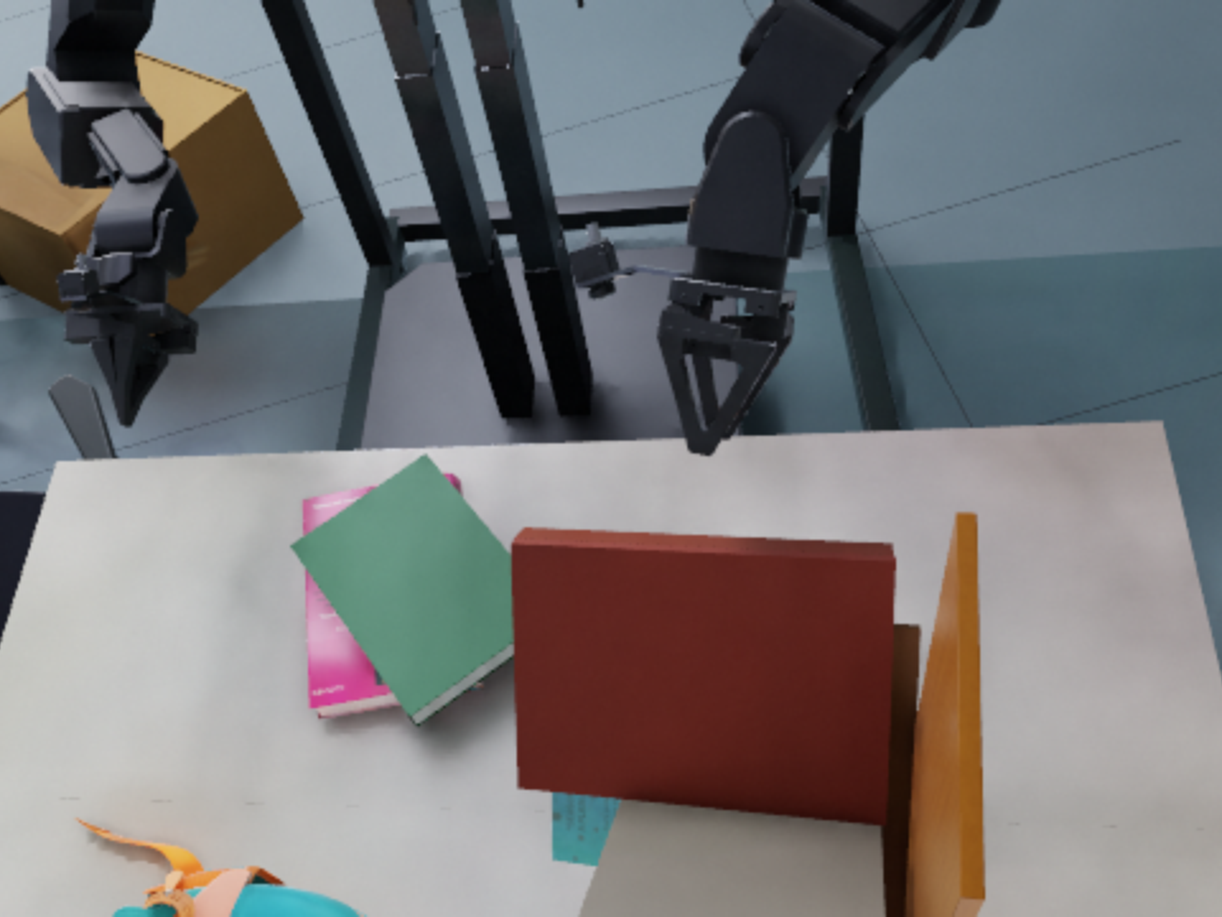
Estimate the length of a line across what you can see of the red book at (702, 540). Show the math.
Actual span ~ 23.3 cm
Opposite edges: (516, 532), (893, 549)
Span in pixels = sqrt((893 - 516)**2 + (549 - 532)**2) = 377 px
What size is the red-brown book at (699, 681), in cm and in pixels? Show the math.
Actual span ~ 23.1 cm
Opposite edges: (514, 673), (890, 690)
Span in pixels = sqrt((890 - 514)**2 + (690 - 673)**2) = 376 px
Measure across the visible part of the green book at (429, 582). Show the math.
Actual span ~ 16.8 cm
Opposite edges: (353, 636), (496, 536)
Span in pixels = sqrt((496 - 353)**2 + (636 - 536)**2) = 174 px
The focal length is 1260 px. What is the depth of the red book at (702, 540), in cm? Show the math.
Distance from the camera = focal length * actual span / span in pixels = 1260 * 23.3 / 377 = 77.9 cm
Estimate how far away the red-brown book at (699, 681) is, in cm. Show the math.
Distance from the camera = focal length * actual span / span in pixels = 1260 * 23.1 / 376 = 77.4 cm
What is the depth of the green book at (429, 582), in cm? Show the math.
Distance from the camera = focal length * actual span / span in pixels = 1260 * 16.8 / 174 = 121.7 cm
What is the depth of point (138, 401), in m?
1.139
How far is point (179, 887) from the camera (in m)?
1.071
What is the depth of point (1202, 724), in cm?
107.0
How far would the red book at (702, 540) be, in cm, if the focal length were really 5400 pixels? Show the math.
Distance from the camera = focal length * actual span / span in pixels = 5400 * 23.3 / 377 = 333.7 cm
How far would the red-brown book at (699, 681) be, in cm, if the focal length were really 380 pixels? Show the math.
Distance from the camera = focal length * actual span / span in pixels = 380 * 23.1 / 376 = 23.3 cm
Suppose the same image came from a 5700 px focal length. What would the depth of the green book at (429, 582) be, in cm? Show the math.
Distance from the camera = focal length * actual span / span in pixels = 5700 * 16.8 / 174 = 550.3 cm
